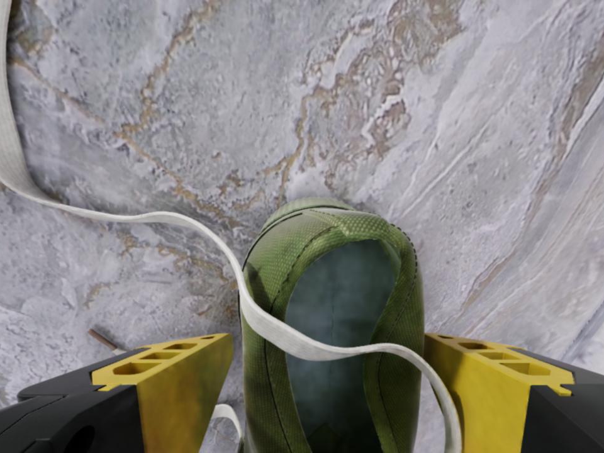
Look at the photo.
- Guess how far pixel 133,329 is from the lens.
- 125 mm
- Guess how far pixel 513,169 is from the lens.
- 114 mm
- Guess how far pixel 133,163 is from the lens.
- 99 mm
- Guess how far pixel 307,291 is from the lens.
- 106 mm
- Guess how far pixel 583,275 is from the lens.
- 145 mm
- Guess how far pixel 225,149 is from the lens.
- 100 mm
